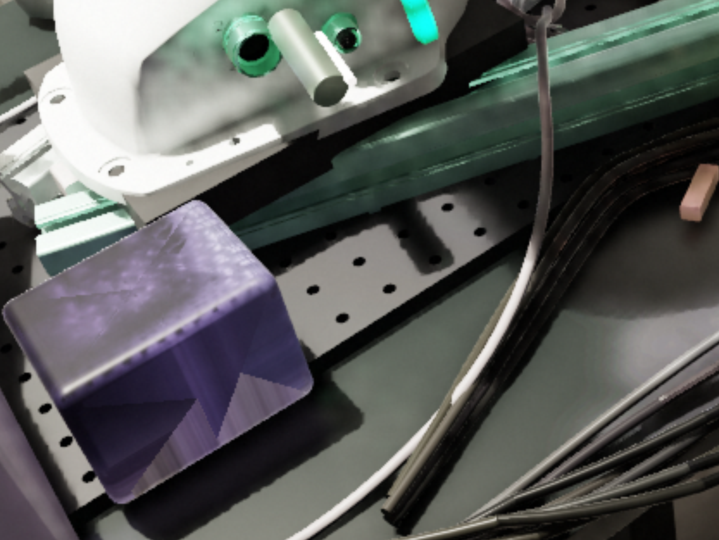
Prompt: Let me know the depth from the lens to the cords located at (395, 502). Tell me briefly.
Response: The depth is 46.4cm.

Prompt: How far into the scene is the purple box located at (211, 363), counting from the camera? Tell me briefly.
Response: Its depth is about 47.9cm.

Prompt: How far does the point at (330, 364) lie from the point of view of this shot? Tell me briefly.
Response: Its depth is about 54.1cm.

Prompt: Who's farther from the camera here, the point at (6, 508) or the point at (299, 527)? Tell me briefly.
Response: My answer is the point at (299, 527).

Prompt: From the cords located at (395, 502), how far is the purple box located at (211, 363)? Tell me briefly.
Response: Around 8.8cm.

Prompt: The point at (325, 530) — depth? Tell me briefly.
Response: The camera is 47.7cm from the point at (325, 530).

